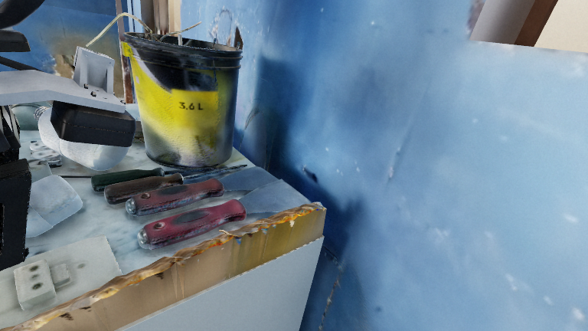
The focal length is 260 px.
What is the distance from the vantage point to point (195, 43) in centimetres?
49.4

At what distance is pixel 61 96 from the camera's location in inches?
5.92

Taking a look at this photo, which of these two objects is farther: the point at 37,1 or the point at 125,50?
the point at 125,50

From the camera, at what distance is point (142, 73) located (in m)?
0.372

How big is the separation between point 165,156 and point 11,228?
11.10 inches

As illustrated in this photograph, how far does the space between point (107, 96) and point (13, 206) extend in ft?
0.275

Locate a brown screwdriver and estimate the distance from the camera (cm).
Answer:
[112,192], 32.2 cm

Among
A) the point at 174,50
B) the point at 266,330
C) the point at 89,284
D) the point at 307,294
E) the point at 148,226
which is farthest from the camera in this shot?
the point at 307,294

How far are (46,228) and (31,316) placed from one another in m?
0.100

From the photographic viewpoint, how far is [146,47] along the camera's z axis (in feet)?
1.139

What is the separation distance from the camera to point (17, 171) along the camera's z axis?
0.141m

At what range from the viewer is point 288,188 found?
40.7 centimetres

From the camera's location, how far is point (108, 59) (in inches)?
7.53

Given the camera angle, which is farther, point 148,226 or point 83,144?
point 83,144

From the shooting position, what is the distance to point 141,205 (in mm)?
309

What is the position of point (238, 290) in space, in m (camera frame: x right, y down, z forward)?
(-0.064, 0.144, 0.299)

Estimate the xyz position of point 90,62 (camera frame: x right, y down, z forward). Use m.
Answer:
(-0.145, -0.074, 0.185)

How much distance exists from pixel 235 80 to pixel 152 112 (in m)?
0.138
